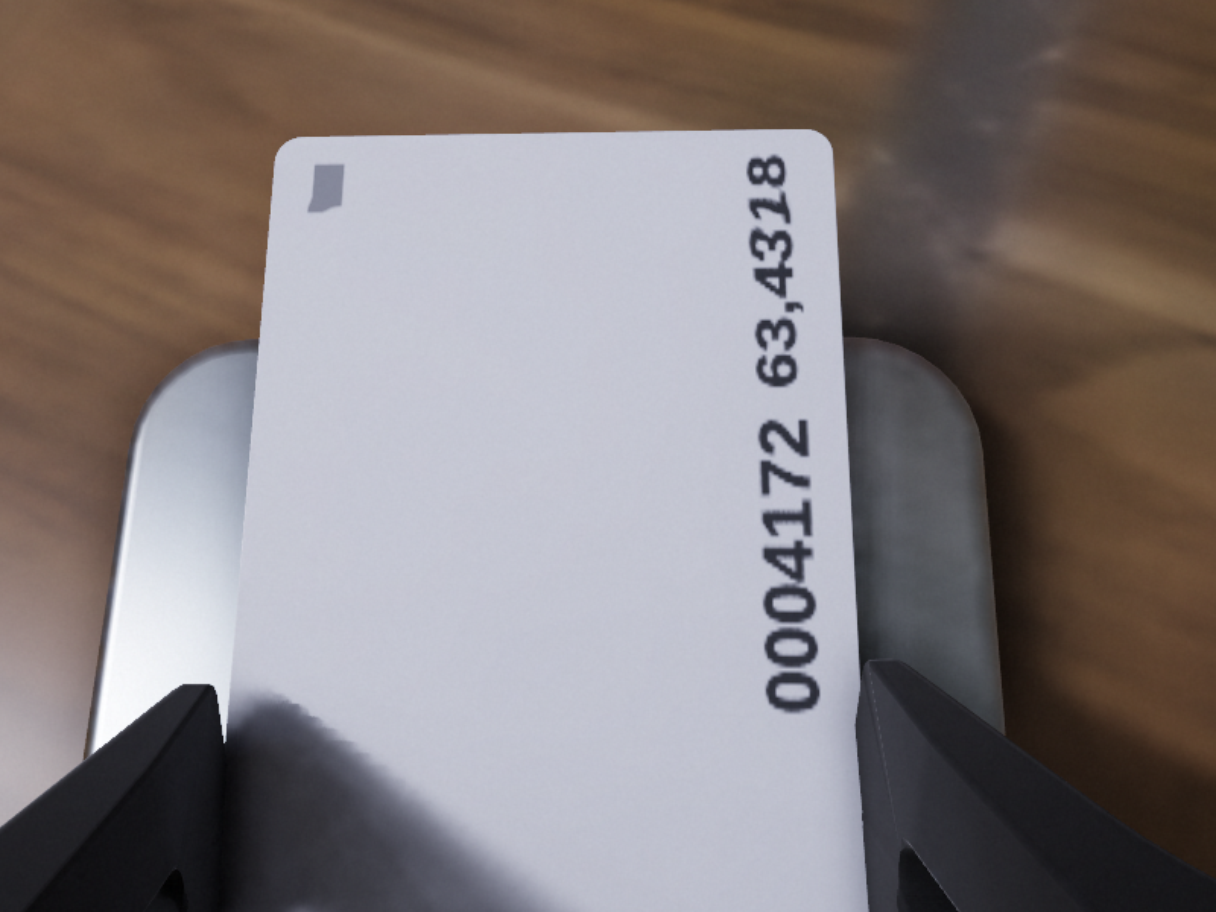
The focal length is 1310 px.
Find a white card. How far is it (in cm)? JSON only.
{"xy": [426, 769], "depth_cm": 11.1}
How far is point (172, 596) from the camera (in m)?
0.14
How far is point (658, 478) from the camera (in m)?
0.12
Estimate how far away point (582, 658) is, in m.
0.11
